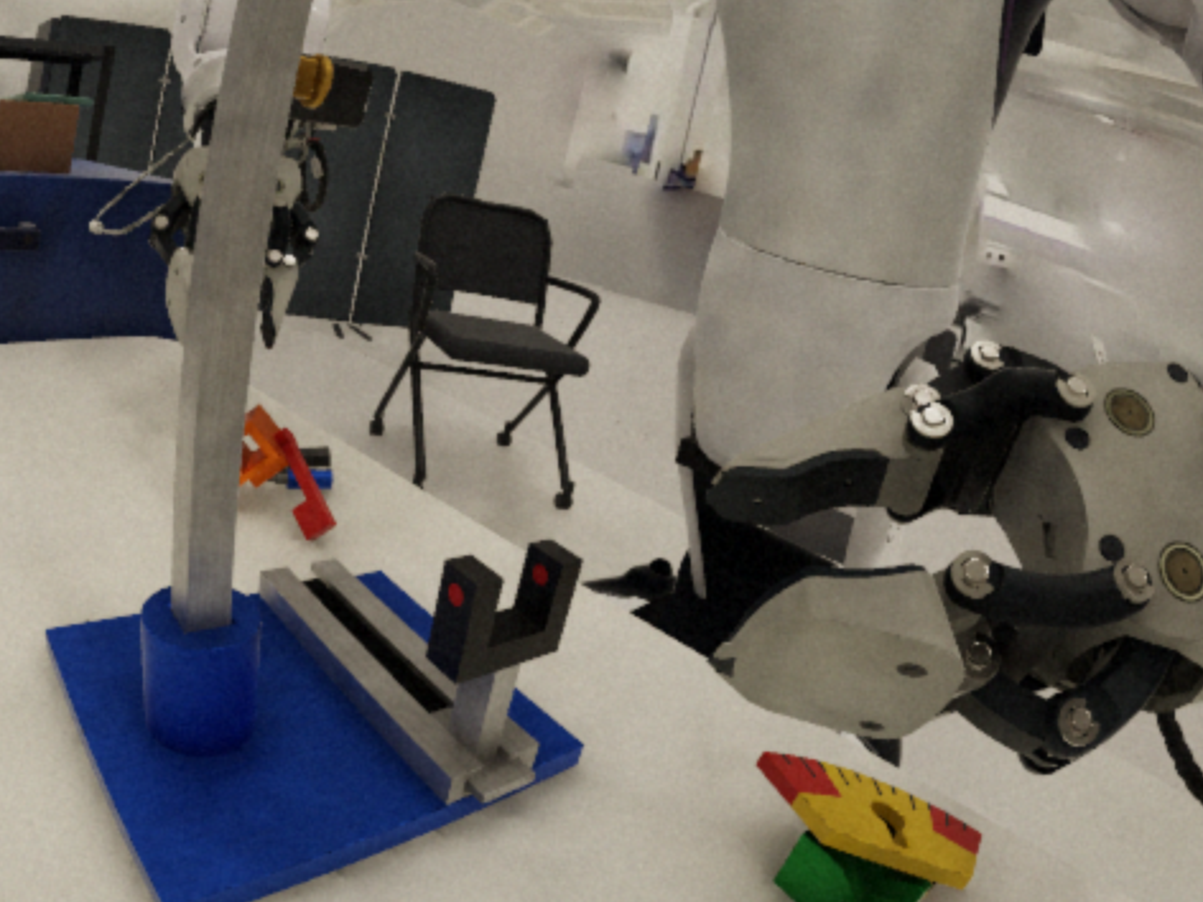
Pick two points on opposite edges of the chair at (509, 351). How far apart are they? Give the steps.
Actual size ≈ 56.9 cm
Endpoints: (408, 336), (588, 363)
Size in pixels = √((588 - 408)² + (363 - 336)²) = 182 px
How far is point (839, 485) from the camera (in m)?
0.155
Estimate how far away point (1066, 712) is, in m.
0.106
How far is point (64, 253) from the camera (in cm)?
61.2
